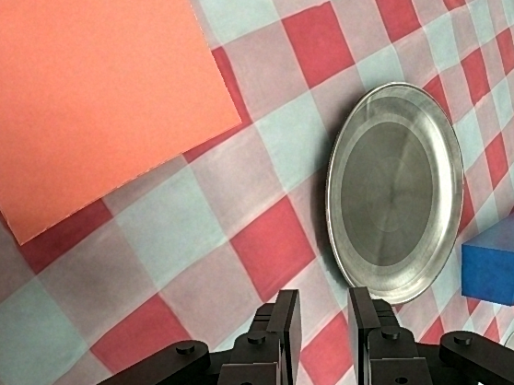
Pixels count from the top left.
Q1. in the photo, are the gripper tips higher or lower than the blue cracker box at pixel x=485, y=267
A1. lower

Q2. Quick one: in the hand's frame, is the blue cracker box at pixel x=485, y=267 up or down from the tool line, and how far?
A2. down 3.8 centimetres

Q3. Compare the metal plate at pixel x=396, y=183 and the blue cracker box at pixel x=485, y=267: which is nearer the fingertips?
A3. the metal plate

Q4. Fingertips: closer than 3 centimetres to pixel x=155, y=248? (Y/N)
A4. N

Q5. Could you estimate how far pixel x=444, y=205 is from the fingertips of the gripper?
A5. 19.0 centimetres

